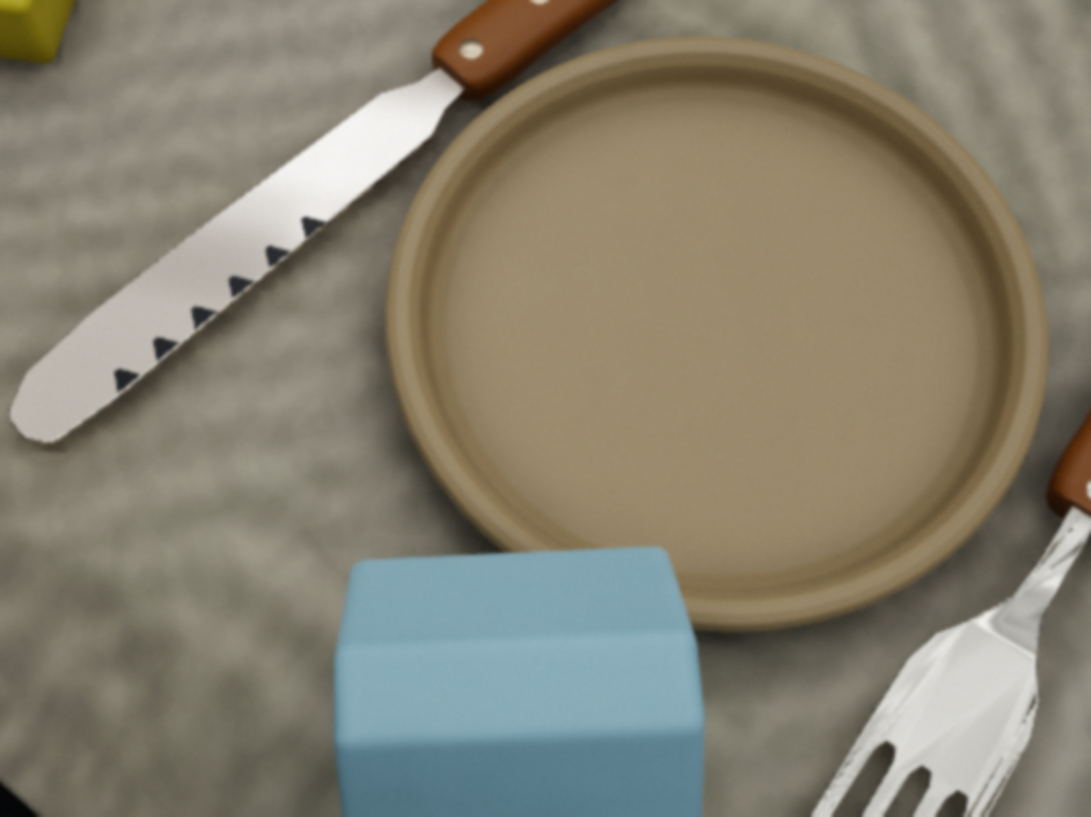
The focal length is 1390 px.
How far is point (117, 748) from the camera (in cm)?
24.6
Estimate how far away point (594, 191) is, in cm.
28.4
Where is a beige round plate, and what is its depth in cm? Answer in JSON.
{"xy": [782, 340], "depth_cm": 27.0}
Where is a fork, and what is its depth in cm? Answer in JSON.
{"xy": [950, 727], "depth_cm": 24.3}
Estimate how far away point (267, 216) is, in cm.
28.3
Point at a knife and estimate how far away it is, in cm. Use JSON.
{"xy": [76, 396], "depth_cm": 26.7}
